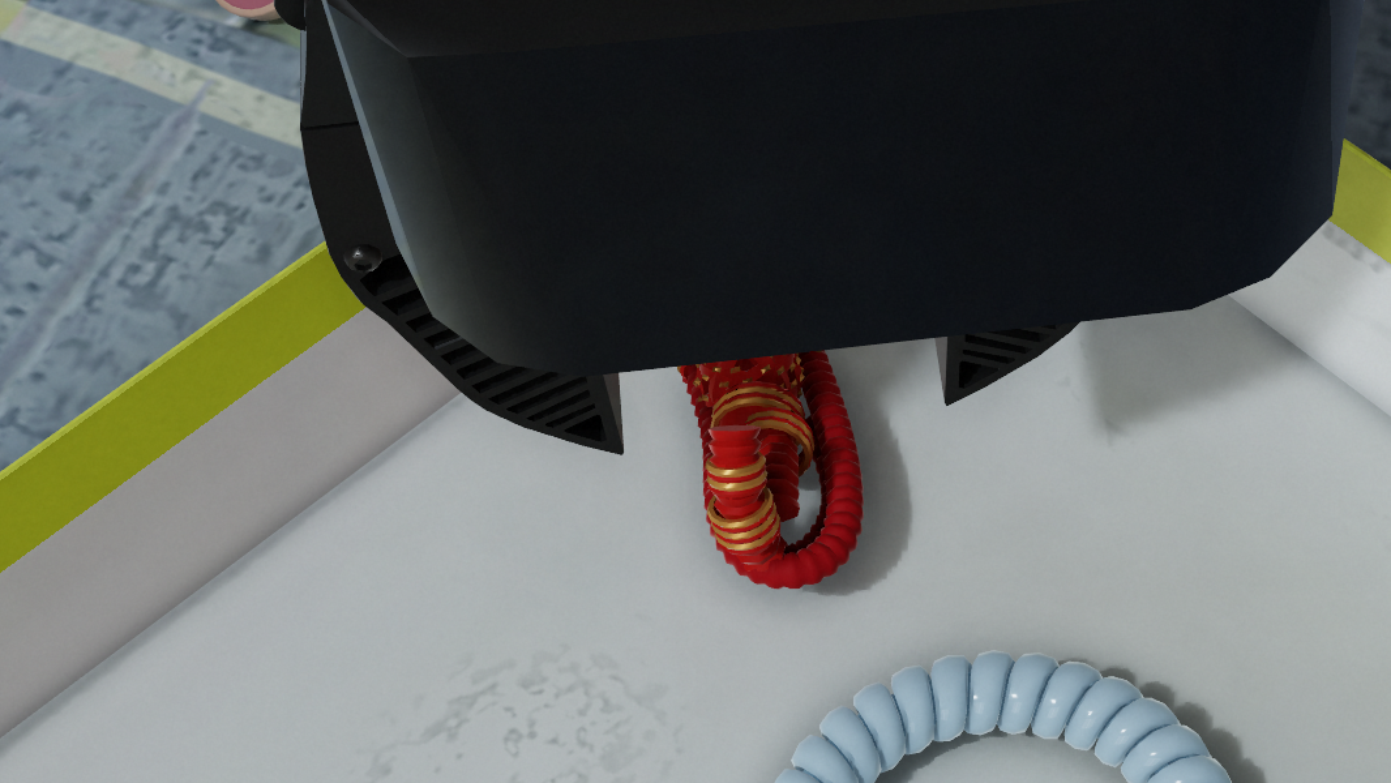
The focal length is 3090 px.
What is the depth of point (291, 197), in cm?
41.5
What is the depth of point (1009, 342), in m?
0.339
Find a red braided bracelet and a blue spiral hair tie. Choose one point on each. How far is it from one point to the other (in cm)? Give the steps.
Red braided bracelet: pixel (737, 453), depth: about 35.2 cm
Blue spiral hair tie: pixel (989, 692), depth: about 35.0 cm
Offset in the image plane: about 3.9 cm
Depth offset = 35.2 - 35.0 = 0.2 cm
Distance = sqrt(offset in the image plane^2 + depth offset^2) = sqrt(3.9^2 + 0.2^2) = 3.9 cm
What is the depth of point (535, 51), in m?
0.129
